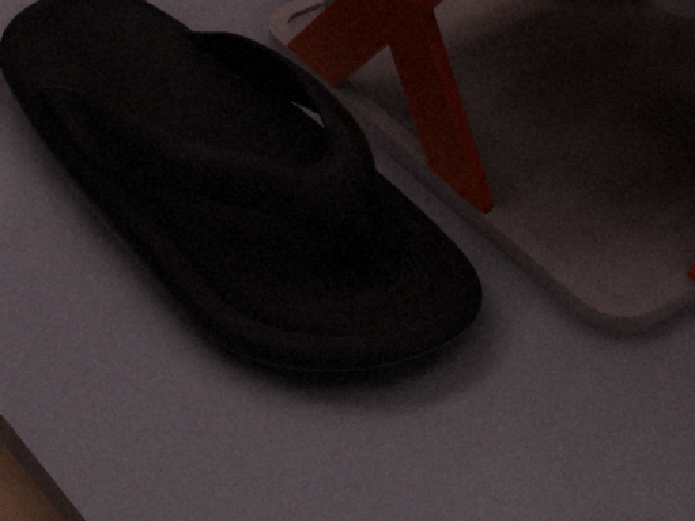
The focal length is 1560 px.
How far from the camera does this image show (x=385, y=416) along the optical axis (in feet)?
2.02

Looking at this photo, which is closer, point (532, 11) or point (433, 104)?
point (433, 104)

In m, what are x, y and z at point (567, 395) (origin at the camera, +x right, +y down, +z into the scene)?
(0.089, 0.054, 0.630)

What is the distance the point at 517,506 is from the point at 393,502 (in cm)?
4.7

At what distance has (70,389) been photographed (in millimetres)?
614

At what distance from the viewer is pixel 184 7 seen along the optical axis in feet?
2.64

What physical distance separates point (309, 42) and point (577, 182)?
14.5cm

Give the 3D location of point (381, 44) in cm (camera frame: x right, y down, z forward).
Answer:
(1.5, -9.6, 69.5)

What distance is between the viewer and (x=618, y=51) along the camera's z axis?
0.79 meters

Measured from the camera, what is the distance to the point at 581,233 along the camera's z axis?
686 mm

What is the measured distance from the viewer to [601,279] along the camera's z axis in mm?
666

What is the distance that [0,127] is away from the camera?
28.57 inches

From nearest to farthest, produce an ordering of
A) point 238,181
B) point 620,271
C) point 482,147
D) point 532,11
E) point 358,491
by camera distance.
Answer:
point 358,491 < point 238,181 < point 620,271 < point 482,147 < point 532,11

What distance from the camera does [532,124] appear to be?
738 mm

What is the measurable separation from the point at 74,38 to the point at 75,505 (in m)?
0.25

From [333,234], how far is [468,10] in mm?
210

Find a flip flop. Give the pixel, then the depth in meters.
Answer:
(276, 289), 0.637 meters

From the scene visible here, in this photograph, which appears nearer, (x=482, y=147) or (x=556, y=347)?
(x=556, y=347)
